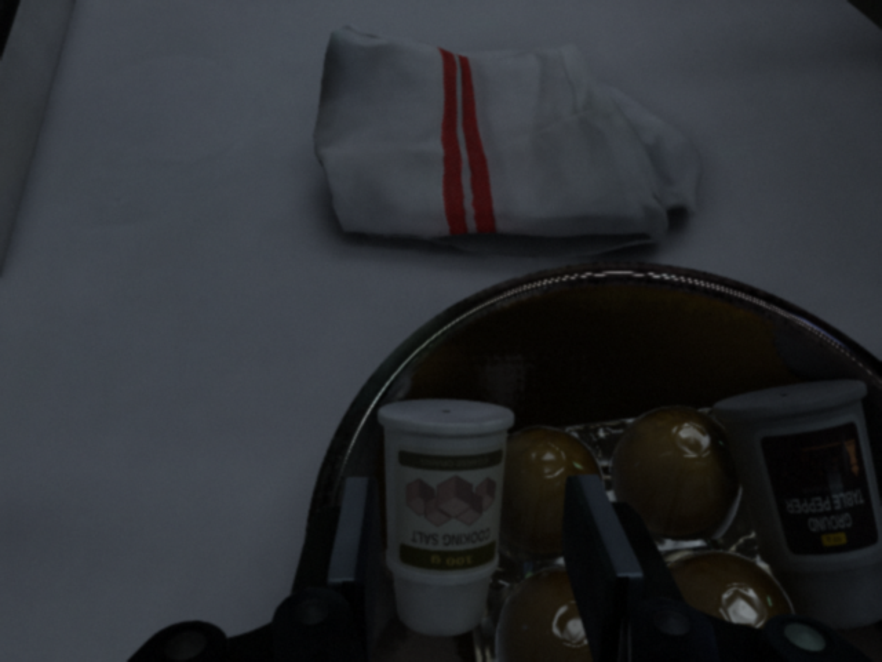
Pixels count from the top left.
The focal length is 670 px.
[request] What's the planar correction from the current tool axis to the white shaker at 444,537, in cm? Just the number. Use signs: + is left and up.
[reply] 1, -4
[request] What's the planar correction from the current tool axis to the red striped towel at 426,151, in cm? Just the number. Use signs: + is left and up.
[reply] 2, 6
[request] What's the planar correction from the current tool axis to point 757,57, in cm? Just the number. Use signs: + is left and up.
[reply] -19, 11
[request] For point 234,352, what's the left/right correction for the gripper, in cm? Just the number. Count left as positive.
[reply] 11
